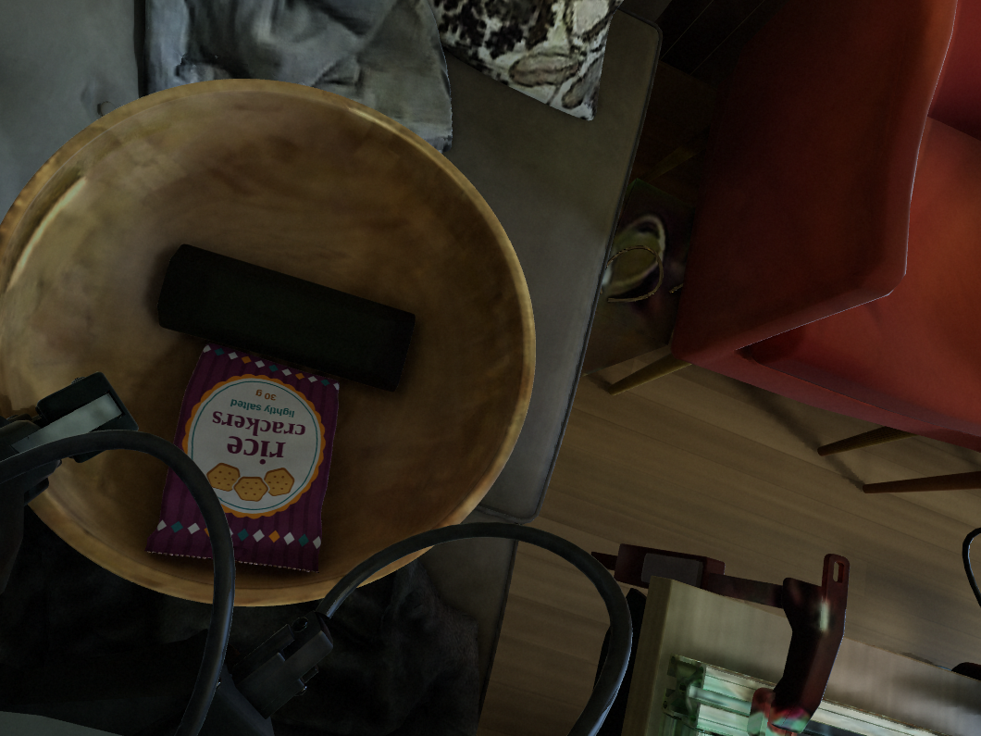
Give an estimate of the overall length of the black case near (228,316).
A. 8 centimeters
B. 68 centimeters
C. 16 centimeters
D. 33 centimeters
C.
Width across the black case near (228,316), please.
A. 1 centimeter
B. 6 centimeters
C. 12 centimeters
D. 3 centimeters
B.
